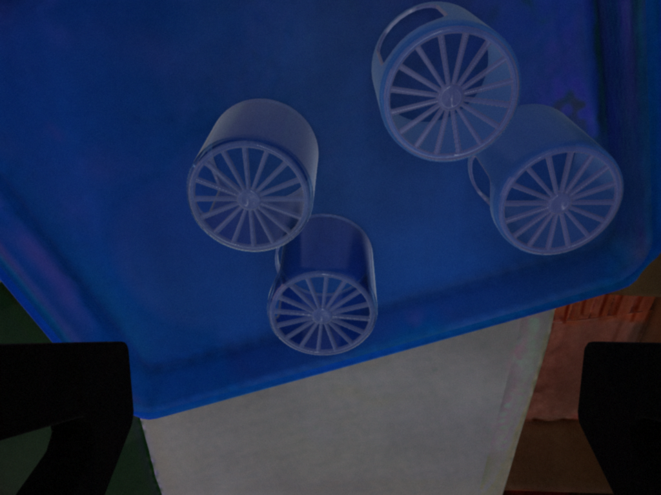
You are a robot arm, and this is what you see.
Quick sanity check: is the clear housing at 316,244 closer than 25 centimeters to the end effector tips?
Yes

Quick sanity check: is the point at 398,5 closer than 50 centimeters to the end effector tips?
Yes

Quick sanity check: is the point at 529,63 closer than 16 centimeters to the end effector tips?
No

